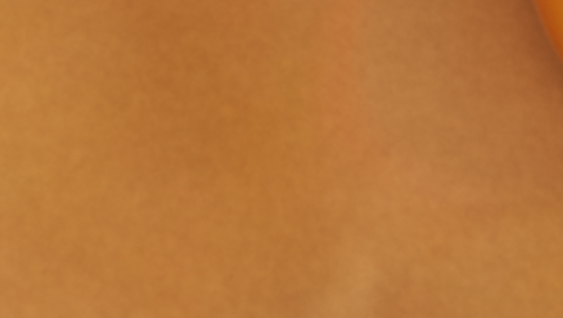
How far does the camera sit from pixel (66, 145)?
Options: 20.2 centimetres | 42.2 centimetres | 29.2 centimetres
20.2 centimetres
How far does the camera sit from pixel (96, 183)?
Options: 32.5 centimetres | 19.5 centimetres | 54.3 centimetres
19.5 centimetres
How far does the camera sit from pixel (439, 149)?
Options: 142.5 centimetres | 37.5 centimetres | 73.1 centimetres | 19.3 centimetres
19.3 centimetres
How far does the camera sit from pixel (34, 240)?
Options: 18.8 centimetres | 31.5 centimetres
18.8 centimetres
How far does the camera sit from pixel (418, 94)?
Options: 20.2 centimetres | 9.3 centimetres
20.2 centimetres
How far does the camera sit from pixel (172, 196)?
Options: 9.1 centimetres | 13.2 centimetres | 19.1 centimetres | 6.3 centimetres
19.1 centimetres
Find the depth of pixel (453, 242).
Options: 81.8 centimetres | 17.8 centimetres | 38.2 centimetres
17.8 centimetres
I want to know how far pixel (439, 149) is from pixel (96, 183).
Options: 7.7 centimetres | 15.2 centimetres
7.7 centimetres
